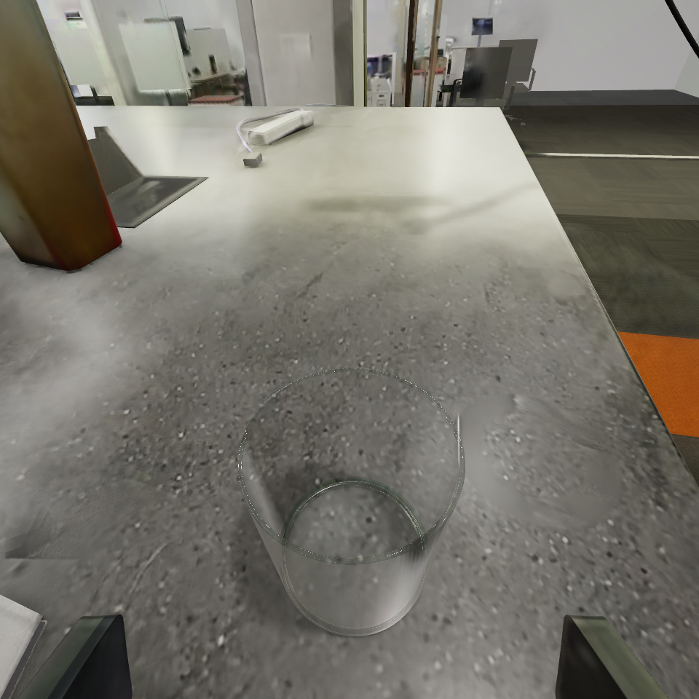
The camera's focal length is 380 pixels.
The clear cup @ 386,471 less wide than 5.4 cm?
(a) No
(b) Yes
a

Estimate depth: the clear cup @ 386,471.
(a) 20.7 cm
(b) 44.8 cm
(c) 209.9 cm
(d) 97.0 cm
a

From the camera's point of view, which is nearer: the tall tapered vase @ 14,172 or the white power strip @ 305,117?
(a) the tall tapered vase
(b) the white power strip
a

